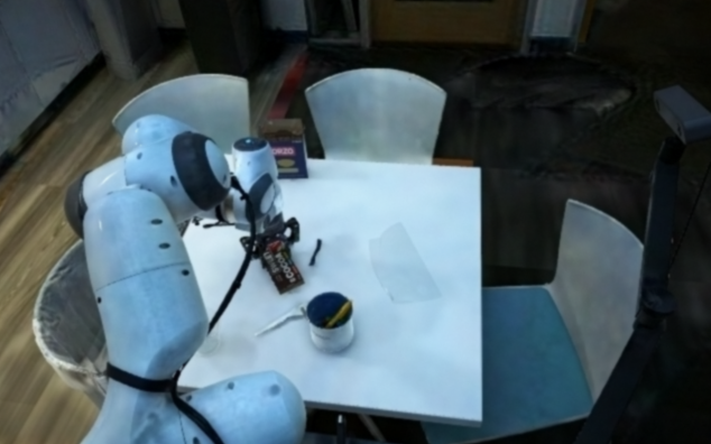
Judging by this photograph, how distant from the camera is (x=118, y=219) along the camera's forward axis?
24.44 inches

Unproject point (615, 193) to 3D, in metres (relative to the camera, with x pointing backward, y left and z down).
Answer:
(-2.545, -1.157, -0.128)

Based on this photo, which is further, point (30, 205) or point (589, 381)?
point (30, 205)

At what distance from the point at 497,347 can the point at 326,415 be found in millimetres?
661

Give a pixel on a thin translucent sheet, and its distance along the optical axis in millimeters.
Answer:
(414,286), 1325 millimeters

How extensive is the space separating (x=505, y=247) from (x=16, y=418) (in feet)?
6.218

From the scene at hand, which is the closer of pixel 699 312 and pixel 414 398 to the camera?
pixel 414 398

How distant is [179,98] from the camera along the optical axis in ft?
6.383

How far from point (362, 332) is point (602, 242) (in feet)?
2.098

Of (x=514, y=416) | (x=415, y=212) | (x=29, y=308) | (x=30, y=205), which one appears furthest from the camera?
(x=30, y=205)

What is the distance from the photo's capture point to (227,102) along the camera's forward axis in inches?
78.70

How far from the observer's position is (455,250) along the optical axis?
140.0 centimetres

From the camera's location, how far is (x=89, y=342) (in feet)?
5.063

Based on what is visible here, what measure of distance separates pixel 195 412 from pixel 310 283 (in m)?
0.758

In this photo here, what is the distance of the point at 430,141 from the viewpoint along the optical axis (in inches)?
77.89

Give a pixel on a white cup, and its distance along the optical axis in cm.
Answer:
(333, 303), 123.4 cm

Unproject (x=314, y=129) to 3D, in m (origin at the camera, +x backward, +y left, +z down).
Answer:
(-3.008, 0.216, -0.488)

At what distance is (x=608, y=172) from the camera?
8.690 feet

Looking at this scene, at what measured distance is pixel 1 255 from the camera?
2468 millimetres
